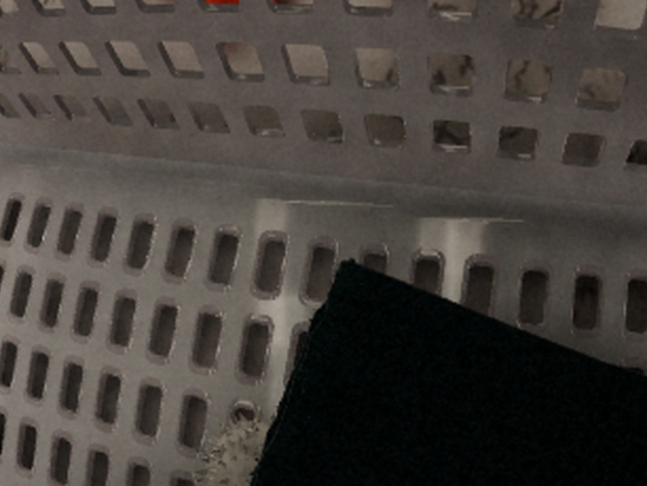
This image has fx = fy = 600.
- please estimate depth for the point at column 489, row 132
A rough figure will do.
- Depth: 3 inches.
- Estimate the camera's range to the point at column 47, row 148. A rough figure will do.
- Roughly 5 inches from the viewpoint.
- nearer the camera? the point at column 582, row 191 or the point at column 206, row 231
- The nearer one is the point at column 582, row 191.
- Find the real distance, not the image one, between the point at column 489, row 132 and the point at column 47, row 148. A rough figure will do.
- Around 4 inches.
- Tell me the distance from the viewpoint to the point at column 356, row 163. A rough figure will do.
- Somewhere near 4 inches.
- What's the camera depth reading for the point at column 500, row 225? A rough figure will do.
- About 4 inches from the camera.
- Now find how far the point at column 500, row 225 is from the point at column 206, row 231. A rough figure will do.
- 2 inches or so.
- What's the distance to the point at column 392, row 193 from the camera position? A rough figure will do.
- It's about 4 inches away.
